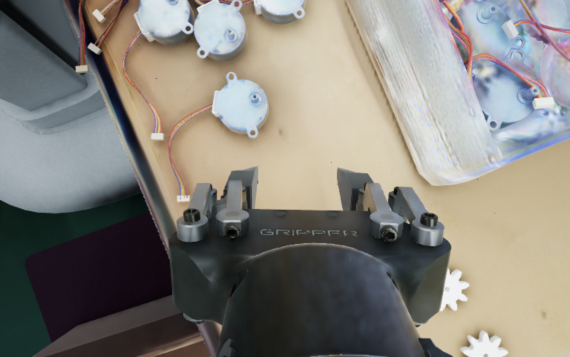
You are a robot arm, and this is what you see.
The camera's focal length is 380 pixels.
Prompt: From the camera's point of view, is the motor at (485, 51) or the grey round wired module at (240, 105) farther away?
A: the grey round wired module
B: the motor
Response: A

Prompt: Camera-to-pixel (258, 19) range?
A: 292 millimeters
B: 144 millimeters
Response: A

Prompt: What depth does the camera see pixel (453, 94) at?
A: 124 millimeters
B: 379 millimeters
C: 217 millimeters
Response: C

Prompt: What's the distance from my viewpoint to pixel (485, 227)?
A: 290 millimeters
B: 523 millimeters
Response: A

Prompt: Give the depth of pixel (23, 233) relative to the camera.
A: 523 millimeters
B: 1032 millimeters
C: 265 millimeters
D: 2036 millimeters
Response: B

Prompt: What's the camera's distance to pixel (54, 230)?
A: 699 millimeters
B: 2253 millimeters
C: 1032 millimeters
D: 1525 millimeters
Response: C

Prompt: Given pixel (31, 228) and pixel (491, 333), return the one farther from the camera.
A: pixel (31, 228)
B: pixel (491, 333)
Response: A

Prompt: Measure the straight-line distance from the grey round wired module at (240, 105) to the motor at (485, 51).
A: 85 millimeters
B: 157 millimeters
Response: B

